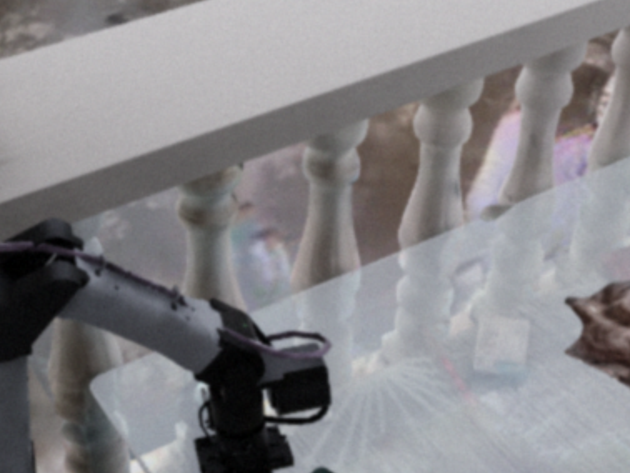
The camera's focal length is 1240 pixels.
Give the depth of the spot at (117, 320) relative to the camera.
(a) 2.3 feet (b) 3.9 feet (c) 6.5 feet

b

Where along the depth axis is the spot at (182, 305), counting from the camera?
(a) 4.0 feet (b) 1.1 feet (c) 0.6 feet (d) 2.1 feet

a

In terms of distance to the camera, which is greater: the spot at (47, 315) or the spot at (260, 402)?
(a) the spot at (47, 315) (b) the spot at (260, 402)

b

